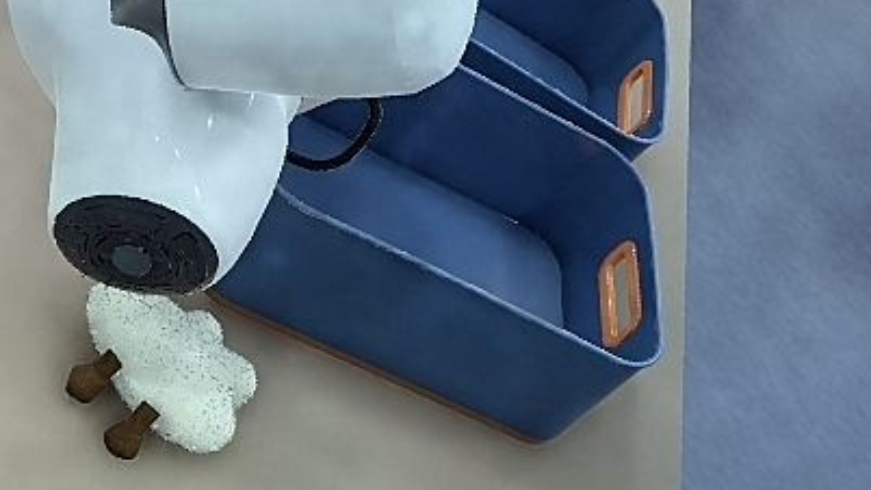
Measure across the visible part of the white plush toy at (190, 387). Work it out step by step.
Physical size: about 8.7 cm
Opposite edges: (87, 364), (246, 401)
Size in pixels = sqrt((246 - 87)^2 + (401 - 364)^2) = 163 px
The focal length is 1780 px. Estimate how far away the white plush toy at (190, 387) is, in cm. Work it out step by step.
Distance from the camera = focal length * physical size / size in pixels = 1780 * 8.7 / 163 = 95.0 cm
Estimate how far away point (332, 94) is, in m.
0.70
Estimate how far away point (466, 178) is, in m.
1.18
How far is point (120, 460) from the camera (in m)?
0.90
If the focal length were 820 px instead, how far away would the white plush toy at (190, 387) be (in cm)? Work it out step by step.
Distance from the camera = focal length * physical size / size in pixels = 820 * 8.7 / 163 = 43.8 cm
